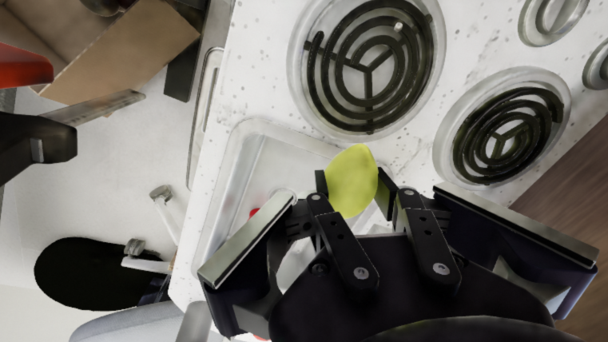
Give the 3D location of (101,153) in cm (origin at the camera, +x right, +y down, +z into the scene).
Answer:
(-71.3, -6.3, 79.0)

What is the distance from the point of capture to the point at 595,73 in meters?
0.211

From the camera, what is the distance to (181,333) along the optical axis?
0.994ft

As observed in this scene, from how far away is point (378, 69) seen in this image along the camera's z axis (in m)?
0.191

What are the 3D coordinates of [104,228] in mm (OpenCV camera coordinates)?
(-850, 244, 953)

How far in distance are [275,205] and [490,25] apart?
0.769 feet

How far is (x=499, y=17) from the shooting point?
0.185 metres

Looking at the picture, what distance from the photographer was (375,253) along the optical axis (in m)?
0.087

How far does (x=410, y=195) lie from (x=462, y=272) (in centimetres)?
4.8

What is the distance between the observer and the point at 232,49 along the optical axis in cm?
18.0

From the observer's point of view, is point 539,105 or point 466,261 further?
point 539,105

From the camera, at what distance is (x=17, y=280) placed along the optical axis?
1.058 metres

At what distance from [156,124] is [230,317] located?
85.4 centimetres

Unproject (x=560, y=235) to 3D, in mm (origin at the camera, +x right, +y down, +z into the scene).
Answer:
(93, 23, 80)

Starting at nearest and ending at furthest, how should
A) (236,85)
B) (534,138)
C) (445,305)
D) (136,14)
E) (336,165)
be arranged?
(445,305), (336,165), (236,85), (534,138), (136,14)

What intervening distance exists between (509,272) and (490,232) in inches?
0.70

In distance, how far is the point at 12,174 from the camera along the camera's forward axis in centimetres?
12.5

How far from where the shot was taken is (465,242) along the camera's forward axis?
106 mm

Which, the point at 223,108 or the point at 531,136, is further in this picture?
the point at 531,136

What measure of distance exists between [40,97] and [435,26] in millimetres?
1052

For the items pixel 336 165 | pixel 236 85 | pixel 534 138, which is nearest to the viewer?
pixel 336 165

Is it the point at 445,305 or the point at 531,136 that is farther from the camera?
the point at 531,136

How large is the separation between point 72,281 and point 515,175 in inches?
63.15
